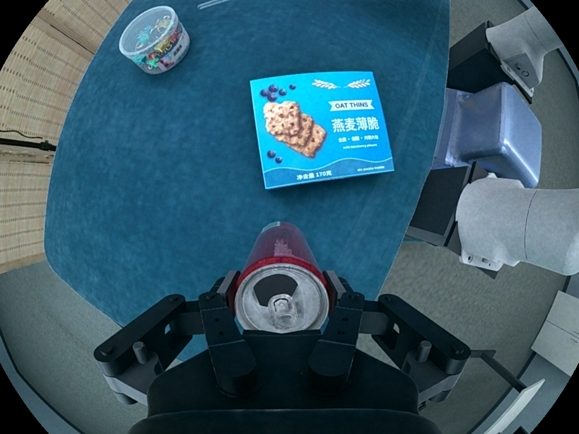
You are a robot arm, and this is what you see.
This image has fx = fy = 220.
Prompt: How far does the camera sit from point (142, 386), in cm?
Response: Around 4.6cm

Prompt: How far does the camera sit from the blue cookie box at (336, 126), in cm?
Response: Around 24.3cm

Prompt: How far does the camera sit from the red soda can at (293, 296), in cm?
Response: Around 12.0cm

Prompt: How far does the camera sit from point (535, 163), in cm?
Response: Around 28.2cm

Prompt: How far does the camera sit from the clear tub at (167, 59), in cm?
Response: Around 24.1cm

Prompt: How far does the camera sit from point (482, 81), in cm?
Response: Around 38.3cm

